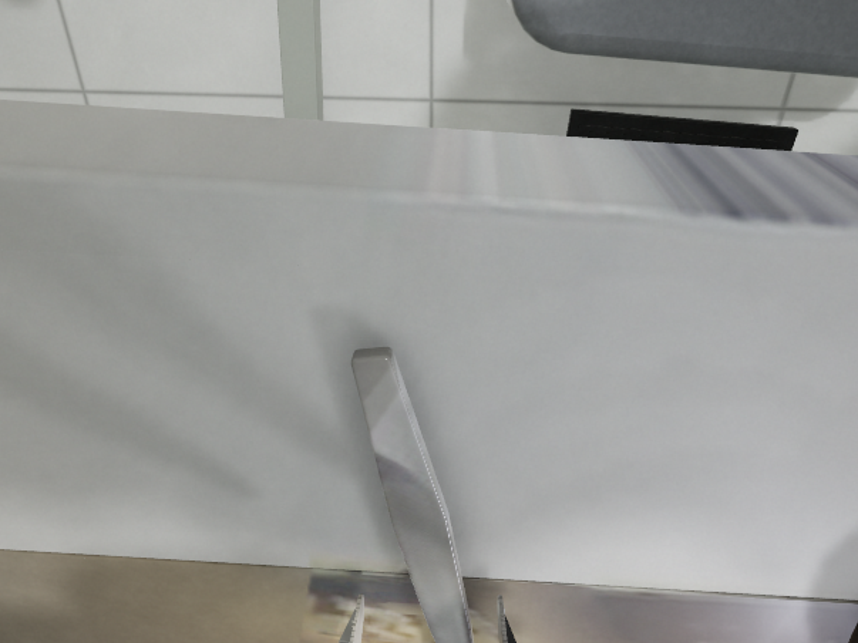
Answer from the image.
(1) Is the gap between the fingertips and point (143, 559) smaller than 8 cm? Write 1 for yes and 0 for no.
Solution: 1
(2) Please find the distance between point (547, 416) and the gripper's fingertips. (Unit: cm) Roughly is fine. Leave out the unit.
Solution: 4
